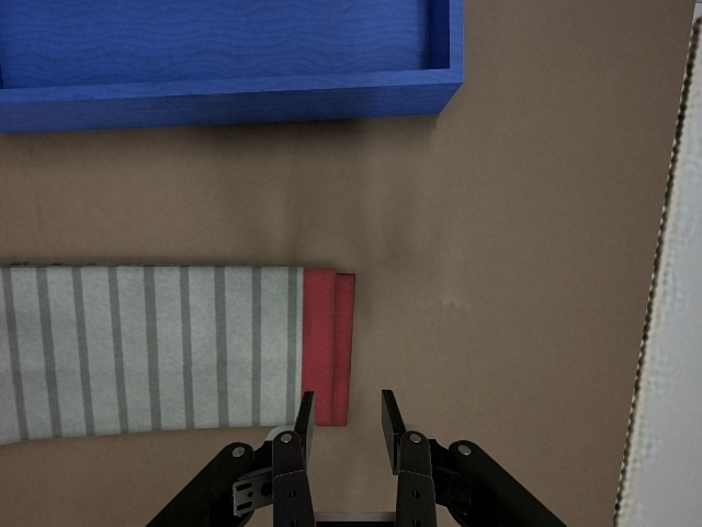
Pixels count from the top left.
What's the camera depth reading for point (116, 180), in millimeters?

Approximately 190 mm.

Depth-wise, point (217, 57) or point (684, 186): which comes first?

Point (217, 57).

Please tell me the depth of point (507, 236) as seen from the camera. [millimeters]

Approximately 206 mm.

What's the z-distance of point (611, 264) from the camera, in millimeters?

Approximately 211 mm.

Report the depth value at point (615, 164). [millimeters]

Approximately 205 mm.

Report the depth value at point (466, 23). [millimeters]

Approximately 192 mm.

